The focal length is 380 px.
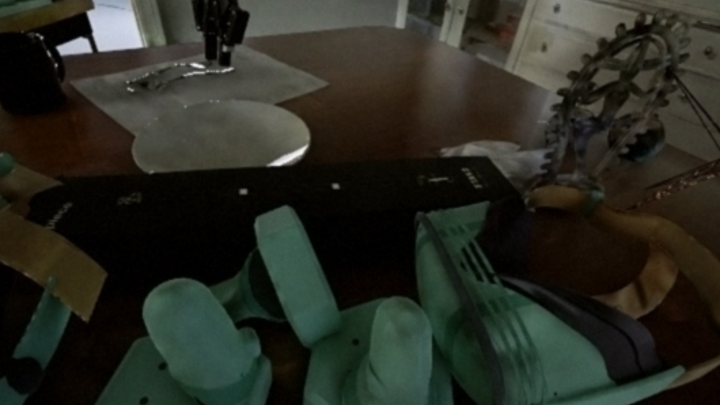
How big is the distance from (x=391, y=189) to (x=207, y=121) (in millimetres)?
330

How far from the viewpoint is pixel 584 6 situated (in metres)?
1.842

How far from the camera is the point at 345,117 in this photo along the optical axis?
0.632m

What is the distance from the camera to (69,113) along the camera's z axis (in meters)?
0.574

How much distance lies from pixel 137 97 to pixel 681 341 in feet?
2.549

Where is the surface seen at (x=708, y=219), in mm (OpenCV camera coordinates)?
(447, 22, 490)

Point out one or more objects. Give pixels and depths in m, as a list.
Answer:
- black mug (40, 82): 0.544 m
- metal decoration (626, 68): 0.382 m

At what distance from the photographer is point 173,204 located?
334 millimetres

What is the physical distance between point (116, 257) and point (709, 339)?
53.3 cm

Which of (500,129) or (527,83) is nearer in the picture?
(500,129)

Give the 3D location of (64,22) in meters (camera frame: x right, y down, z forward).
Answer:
(-0.709, -0.431, 0.908)

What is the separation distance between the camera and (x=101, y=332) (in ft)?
1.010

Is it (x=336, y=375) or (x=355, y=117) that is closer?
(x=336, y=375)

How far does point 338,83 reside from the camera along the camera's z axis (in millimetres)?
740

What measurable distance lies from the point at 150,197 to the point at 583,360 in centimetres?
35.4

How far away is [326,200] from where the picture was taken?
0.355 meters

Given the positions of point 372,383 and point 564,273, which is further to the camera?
point 564,273

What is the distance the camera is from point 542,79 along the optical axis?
215.2 cm
